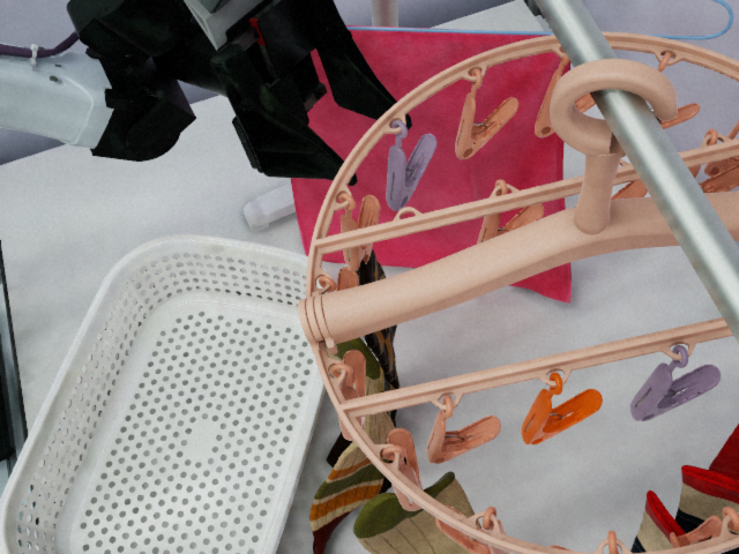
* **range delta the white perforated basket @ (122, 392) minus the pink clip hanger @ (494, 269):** 0.403 meters.
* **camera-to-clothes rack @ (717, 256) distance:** 0.302 meters.
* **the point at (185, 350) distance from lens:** 0.875 meters.
